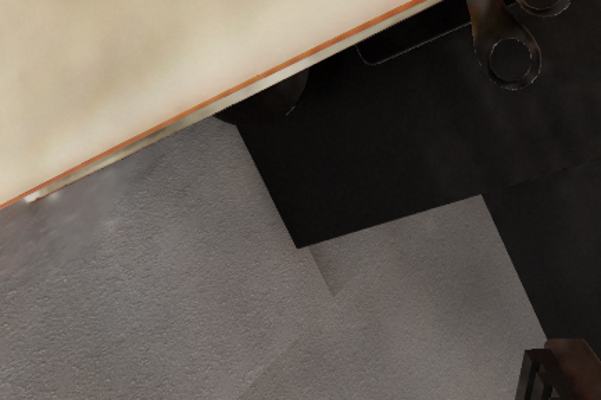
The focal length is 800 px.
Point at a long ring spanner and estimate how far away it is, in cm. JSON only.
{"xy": [486, 34], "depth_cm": 45.1}
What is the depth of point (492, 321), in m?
1.409
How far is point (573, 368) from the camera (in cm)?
8.9
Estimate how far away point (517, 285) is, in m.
1.515
